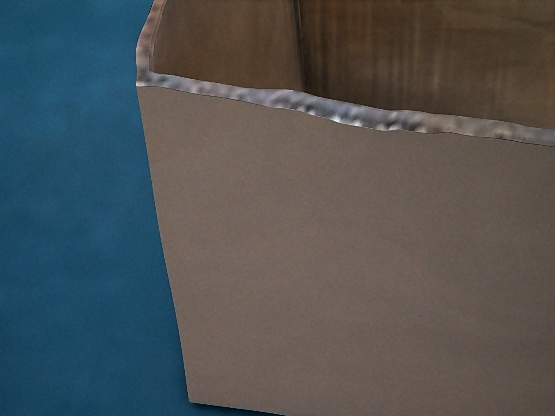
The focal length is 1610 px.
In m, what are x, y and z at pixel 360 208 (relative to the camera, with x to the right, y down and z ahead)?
(0.021, 0.000, 0.410)

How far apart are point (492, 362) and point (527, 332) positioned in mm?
20

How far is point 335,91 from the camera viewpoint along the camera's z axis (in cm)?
56.7

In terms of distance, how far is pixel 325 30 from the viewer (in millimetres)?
547

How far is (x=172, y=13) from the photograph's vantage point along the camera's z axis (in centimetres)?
40.9

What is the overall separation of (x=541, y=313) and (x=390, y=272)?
4.3cm

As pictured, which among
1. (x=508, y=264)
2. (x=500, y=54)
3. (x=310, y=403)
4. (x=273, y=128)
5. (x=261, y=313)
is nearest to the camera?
(x=273, y=128)

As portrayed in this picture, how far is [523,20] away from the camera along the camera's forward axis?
1.732 ft

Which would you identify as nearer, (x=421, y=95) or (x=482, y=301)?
(x=482, y=301)

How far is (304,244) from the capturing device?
43.0cm

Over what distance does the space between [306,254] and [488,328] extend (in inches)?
2.21

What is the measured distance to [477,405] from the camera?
1.565 ft

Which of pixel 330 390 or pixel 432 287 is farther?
pixel 330 390

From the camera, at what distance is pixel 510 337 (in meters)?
0.447

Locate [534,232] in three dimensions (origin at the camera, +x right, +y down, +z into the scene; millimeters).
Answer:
(65, 6, 404)

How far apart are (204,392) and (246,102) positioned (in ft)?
0.491

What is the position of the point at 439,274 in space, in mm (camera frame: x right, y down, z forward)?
(43, 18, 427)

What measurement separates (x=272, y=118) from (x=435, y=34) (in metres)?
0.169

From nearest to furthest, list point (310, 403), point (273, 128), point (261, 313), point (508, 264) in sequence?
point (273, 128) < point (508, 264) < point (261, 313) < point (310, 403)

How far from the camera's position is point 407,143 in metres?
0.379

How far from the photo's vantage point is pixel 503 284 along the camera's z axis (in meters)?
0.426

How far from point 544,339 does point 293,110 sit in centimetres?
11.2

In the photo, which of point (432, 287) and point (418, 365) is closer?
point (432, 287)
